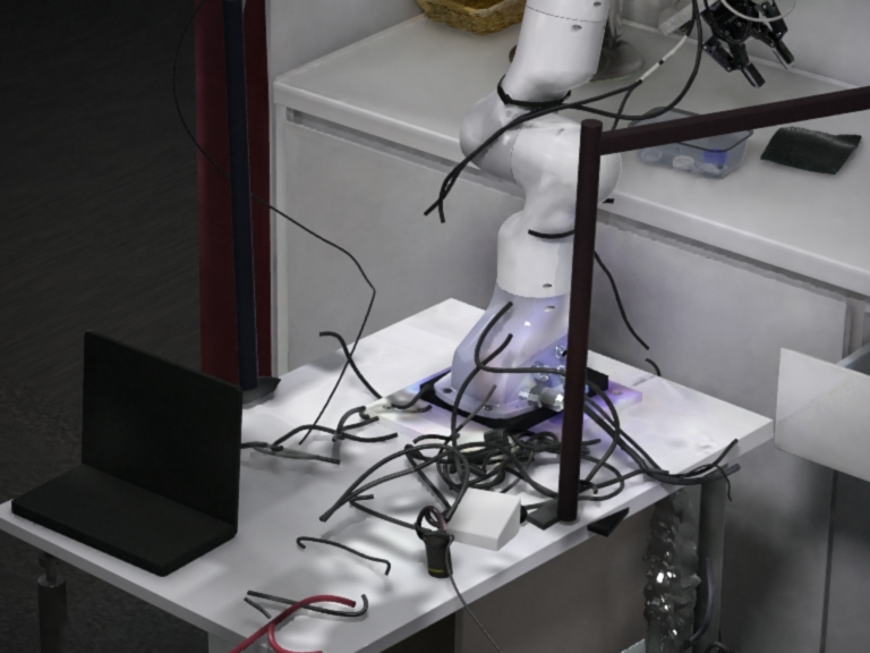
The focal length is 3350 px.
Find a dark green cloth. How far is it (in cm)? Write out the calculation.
Location: (807, 155)
Edges: (766, 144), (850, 155)
Apparent size = sqrt((850 - 766)^2 + (155 - 144)^2) = 85 px
Actual size ≈ 12.7 cm
Distance = focal length * actual size / apparent size = 3350 * 12.7 / 85 = 500.5 cm
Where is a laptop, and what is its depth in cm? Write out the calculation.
Location: (184, 424)
Edges: (108, 554), (188, 367)
Apparent size = sqrt((188 - 108)^2 + (554 - 367)^2) = 203 px
Actual size ≈ 25.6 cm
Distance = focal length * actual size / apparent size = 3350 * 25.6 / 203 = 422.5 cm
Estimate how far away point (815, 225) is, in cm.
485.7
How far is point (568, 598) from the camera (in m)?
4.459
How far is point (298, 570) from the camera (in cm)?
421.0
